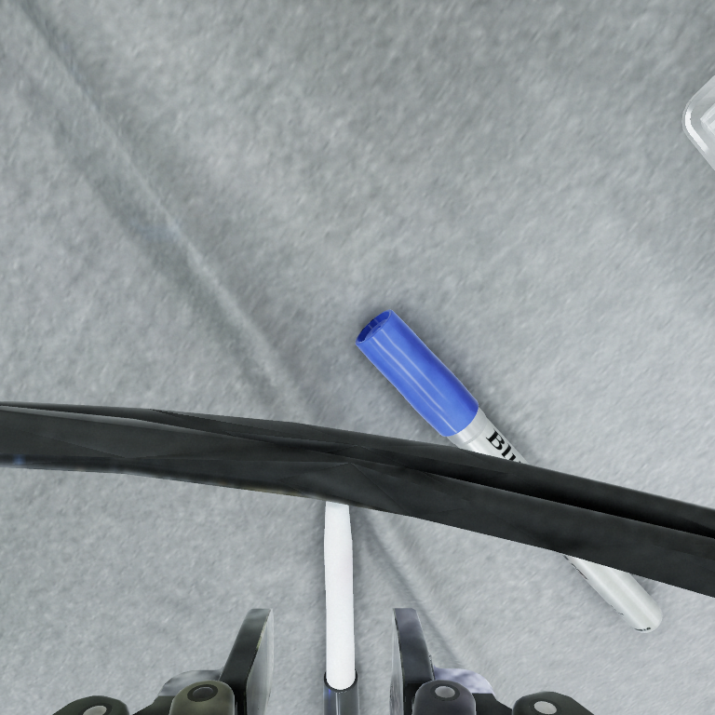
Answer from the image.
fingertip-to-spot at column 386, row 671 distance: 10.2 centimeters
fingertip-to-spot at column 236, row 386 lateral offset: 3.5 centimeters left
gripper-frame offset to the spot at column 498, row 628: 6.5 centimeters right; 3.0 centimeters down; 7.3 centimeters forward
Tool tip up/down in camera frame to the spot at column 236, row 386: up
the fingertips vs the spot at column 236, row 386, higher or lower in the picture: lower
